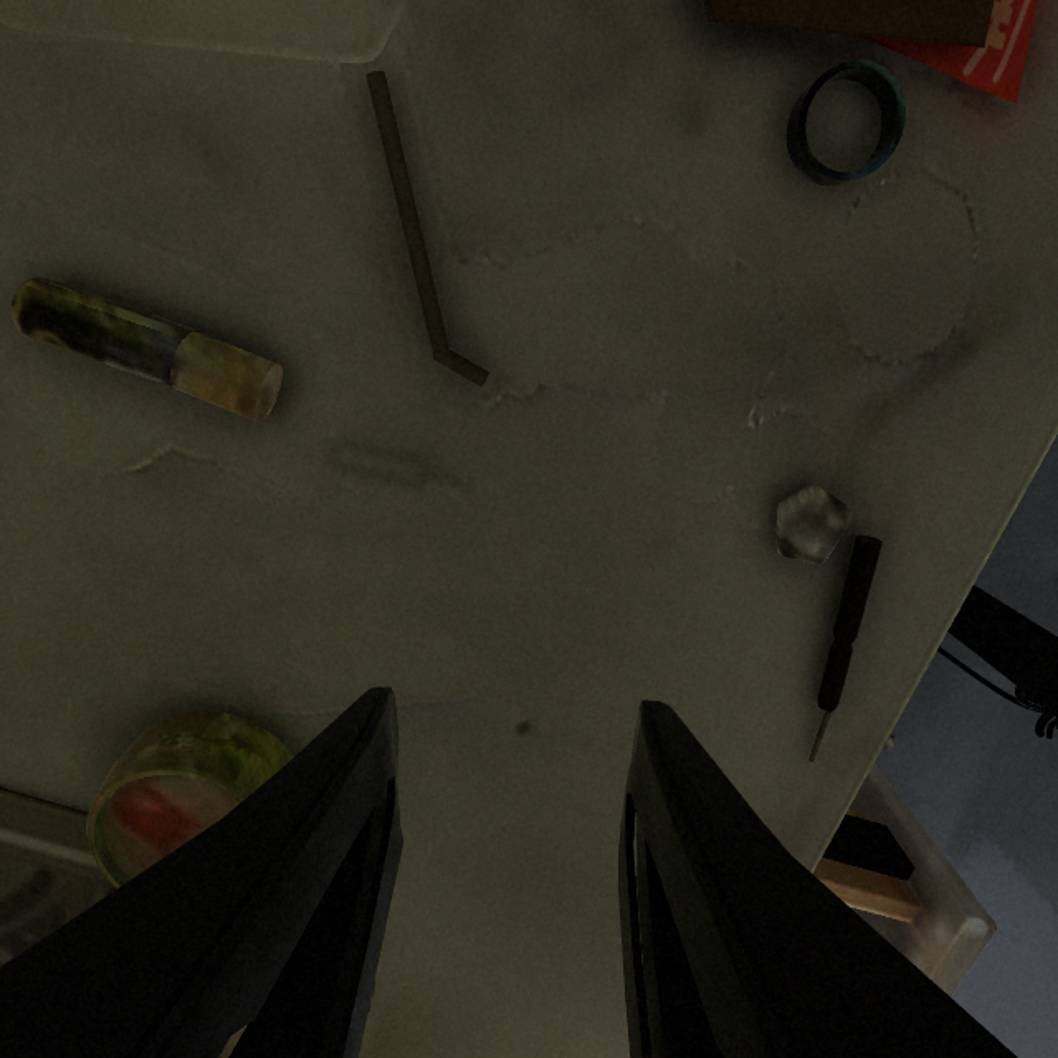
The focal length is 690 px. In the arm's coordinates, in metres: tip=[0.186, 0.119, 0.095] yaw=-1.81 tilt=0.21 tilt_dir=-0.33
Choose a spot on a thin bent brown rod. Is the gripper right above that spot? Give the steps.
Thin bent brown rod: at (417, 242)
Spot straight below the gripper: (519, 544)
Offset right in the image: about -0.024 m
Offset up in the image: about 0.070 m
Image right, in the arm's axes = (cos(yaw), sin(yaw)) = (cos(-1.81), sin(-1.81)) = (-0.237, -0.972)
Image up, in the arm's axes = (-sin(yaw), cos(yaw)) = (0.972, -0.237)
Move = offset right * image right + offset up * image up = -0.024 * (-0.237, -0.972) + 0.070 * (0.972, -0.237) = (0.074, 0.007) m
Target = tip + move = (0.186, 0.119) + (0.074, 0.007) = (0.260, 0.126) m
Length of the move = sqrt(0.074^2 + 0.007^2) = 0.074 m
Lined up (within 0.02 m)? 0.074 >= 0.02, so no
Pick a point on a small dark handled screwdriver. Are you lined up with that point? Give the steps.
Small dark handled screwdriver: at (834, 685)
Spot straight below the gripper: (519, 544)
Offset right in the image: about 0.083 m
Offset up in the image: about -0.034 m
Image right, in the arm's axes = (cos(yaw), sin(yaw)) = (cos(-1.81), sin(-1.81)) = (-0.237, -0.972)
Image up, in the arm's axes = (-sin(yaw), cos(yaw)) = (0.972, -0.237)
Move = offset right * image right + offset up * image up = 0.083 * (-0.237, -0.972) + (-0.034) * (0.972, -0.237) = (-0.053, -0.073) m
Target = tip + move = (0.186, 0.119) + (-0.053, -0.073) = (0.133, 0.046) m
Length of the move = sqrt((-0.053)^2 + (-0.073)^2) = 0.090 m
Lined up (within 0.02 m)? 0.090 >= 0.02, so no
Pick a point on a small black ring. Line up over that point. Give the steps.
Small black ring: at (890, 96)
Spot straight below the gripper: (519, 544)
Offset right in the image: about 0.072 m
Offset up in the image: about 0.101 m
Image right, in the arm's axes = (cos(yaw), sin(yaw)) = (cos(-1.81), sin(-1.81)) = (-0.237, -0.972)
Image up, in the arm's axes = (-sin(yaw), cos(yaw)) = (0.972, -0.237)
Move = offset right * image right + offset up * image up = 0.072 * (-0.237, -0.972) + 0.101 * (0.972, -0.237) = (0.081, -0.094) m
Target = tip + move = (0.186, 0.119) + (0.081, -0.094) = (0.267, 0.025) m
Length of the move = sqrt(0.081^2 + (-0.094)^2) = 0.124 m
Lined up already (within 0.02 m)? 0.124 >= 0.02, so no
